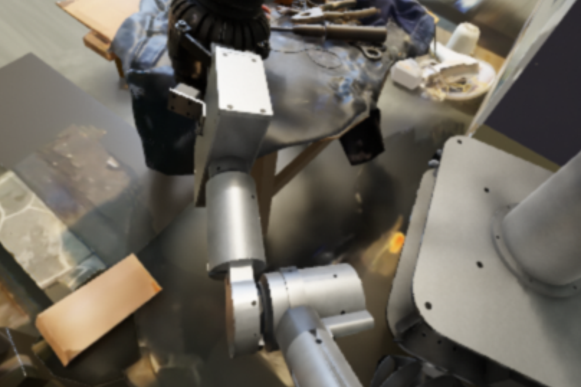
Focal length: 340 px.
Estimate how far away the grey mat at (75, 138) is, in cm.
90.7
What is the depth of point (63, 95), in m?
1.03
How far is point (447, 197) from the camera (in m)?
0.72
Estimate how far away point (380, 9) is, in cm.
76.9
